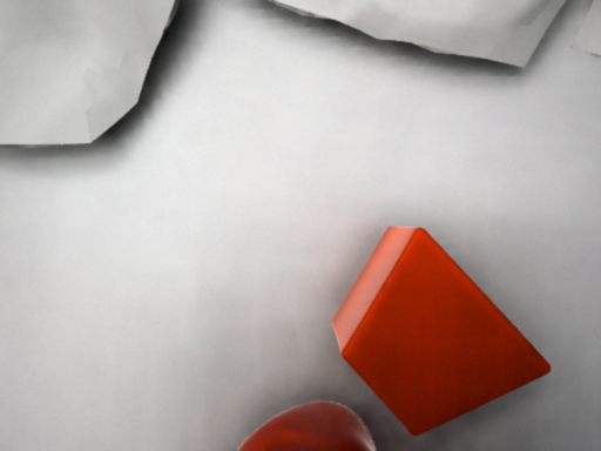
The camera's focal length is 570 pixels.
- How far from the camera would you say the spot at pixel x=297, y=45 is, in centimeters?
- It's roughly 15.9 centimeters from the lens.
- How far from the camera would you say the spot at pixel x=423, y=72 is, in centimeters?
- It's roughly 15.8 centimeters from the lens.
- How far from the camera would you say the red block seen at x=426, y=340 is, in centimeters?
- It's roughly 11.9 centimeters from the lens.
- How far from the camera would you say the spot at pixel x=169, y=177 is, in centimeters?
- It's roughly 16.0 centimeters from the lens.
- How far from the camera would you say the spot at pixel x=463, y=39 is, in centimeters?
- It's roughly 14.1 centimeters from the lens.
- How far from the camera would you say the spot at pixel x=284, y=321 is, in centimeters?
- It's roughly 16.0 centimeters from the lens.
